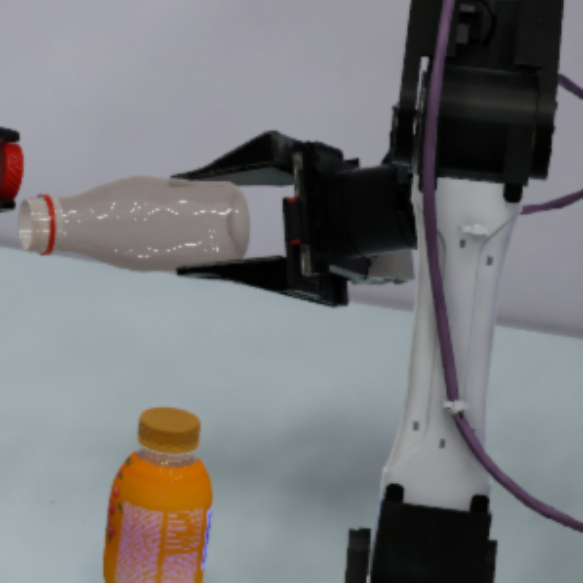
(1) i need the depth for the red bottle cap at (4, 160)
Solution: roughly 3.58m
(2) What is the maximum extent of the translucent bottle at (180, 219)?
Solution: roughly 0.15m
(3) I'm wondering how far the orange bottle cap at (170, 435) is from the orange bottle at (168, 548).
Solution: roughly 0.07m
